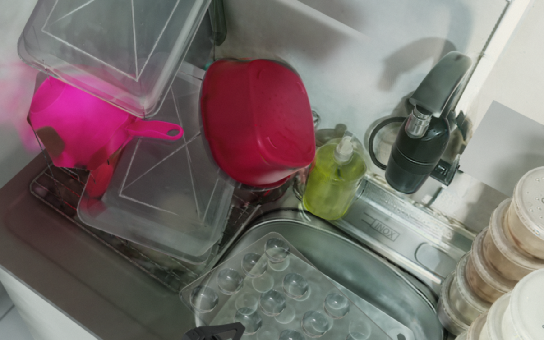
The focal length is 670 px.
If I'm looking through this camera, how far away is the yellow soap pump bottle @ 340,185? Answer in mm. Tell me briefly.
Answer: About 1192 mm.
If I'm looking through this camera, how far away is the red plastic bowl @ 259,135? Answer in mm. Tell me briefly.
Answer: About 1021 mm.
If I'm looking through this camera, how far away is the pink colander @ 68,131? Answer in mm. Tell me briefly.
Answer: About 981 mm.
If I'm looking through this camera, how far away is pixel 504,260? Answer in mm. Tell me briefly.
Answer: About 973 mm.
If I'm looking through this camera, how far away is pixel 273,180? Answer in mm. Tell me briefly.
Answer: About 1075 mm.
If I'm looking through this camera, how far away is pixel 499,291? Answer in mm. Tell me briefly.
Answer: About 1007 mm.
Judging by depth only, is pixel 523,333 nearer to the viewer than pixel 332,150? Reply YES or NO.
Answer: YES
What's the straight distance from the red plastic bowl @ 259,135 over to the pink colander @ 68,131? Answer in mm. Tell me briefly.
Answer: Around 281 mm.
